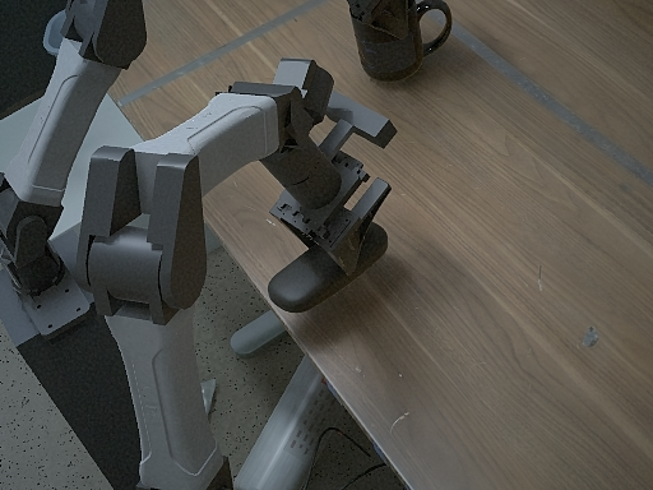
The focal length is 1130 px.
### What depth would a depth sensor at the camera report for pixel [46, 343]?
about 145 cm

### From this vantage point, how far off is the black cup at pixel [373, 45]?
about 155 cm

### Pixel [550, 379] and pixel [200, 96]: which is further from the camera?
pixel [200, 96]

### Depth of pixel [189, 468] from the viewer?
about 102 cm

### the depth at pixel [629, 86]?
about 150 cm

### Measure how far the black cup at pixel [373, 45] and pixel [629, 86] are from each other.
about 35 cm

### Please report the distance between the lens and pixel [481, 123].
about 151 cm

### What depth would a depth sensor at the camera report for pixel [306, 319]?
about 135 cm

